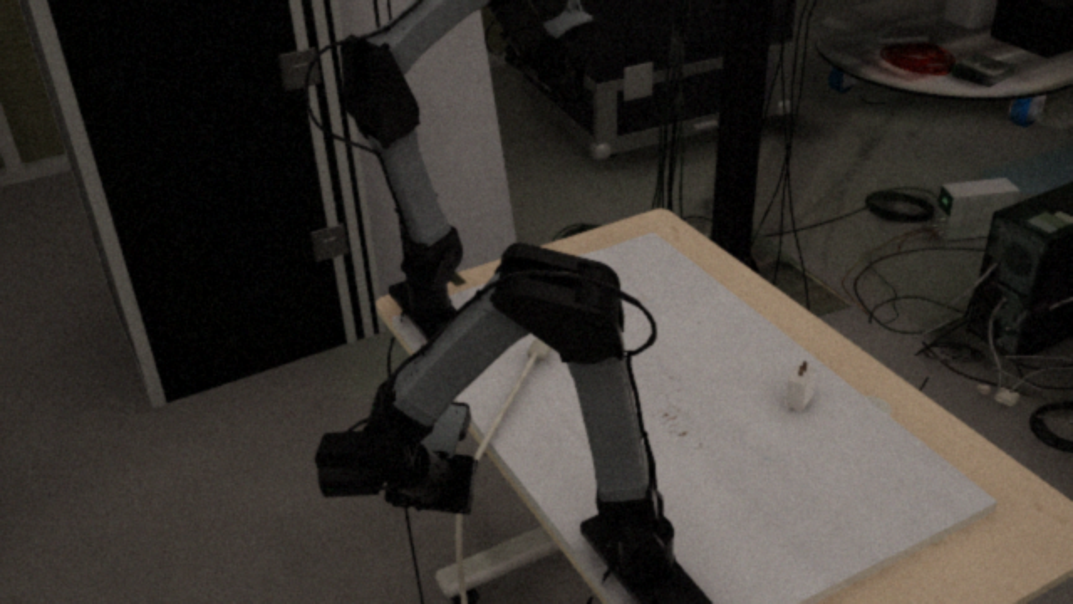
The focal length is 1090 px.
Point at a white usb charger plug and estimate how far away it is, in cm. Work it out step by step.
Location: (800, 381)
Edges: (796, 409), (804, 361)
Size in pixels = sqrt((804 - 796)^2 + (409 - 361)^2) = 49 px
Physical size: about 6.9 cm
Depth = focal length * physical size / size in pixels = 1090 * 6.9 / 49 = 153.5 cm
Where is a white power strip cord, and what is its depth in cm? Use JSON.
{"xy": [537, 348], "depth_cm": 165.0}
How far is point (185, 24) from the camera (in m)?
2.257
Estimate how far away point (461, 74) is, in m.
2.929
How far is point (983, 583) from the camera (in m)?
1.294
